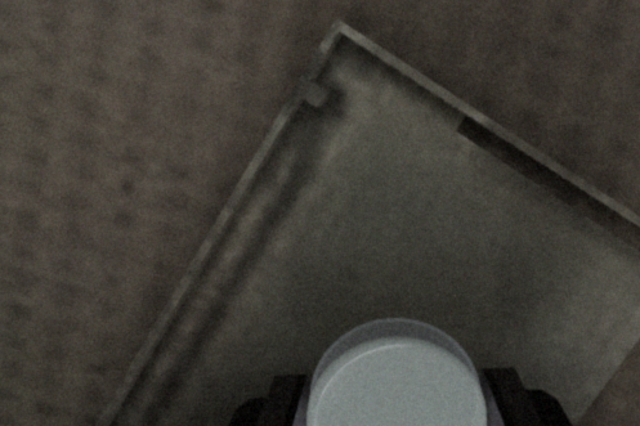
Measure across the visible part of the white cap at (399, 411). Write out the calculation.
Actual size ≈ 3.6 cm
Edge pixels: (306, 411), (486, 411)
Size in pixels = 486 - 306 = 180 px
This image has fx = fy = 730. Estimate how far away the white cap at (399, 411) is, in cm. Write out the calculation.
Depth = focal length · actual size / size in pixels = 730 · 3.6 / 180 = 14.6 cm
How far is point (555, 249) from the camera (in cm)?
17.6
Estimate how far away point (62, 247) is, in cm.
18.1
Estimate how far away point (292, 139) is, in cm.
17.2
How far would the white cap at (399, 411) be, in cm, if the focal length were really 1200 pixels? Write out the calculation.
Depth = focal length · actual size / size in pixels = 1200 · 3.6 / 180 = 24.0 cm
